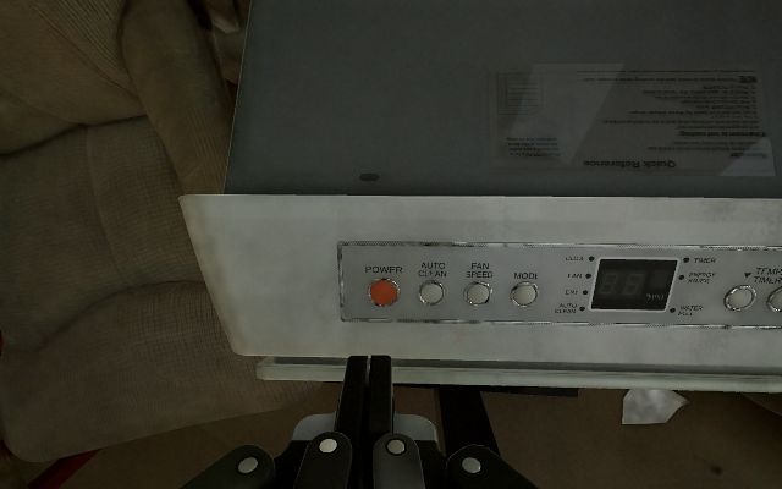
[INFO] L/R offset from the jaws to the surface at (409, 4): Right by 1.9 cm
[INFO] jaw tips to the surface at (600, 20) forward along the tool axis: 14.3 cm
[INFO] measured fingertip distance to the surface at (412, 45): 18.9 cm
[INFO] gripper lateral delta to the surface at (600, 20): Right by 12.9 cm
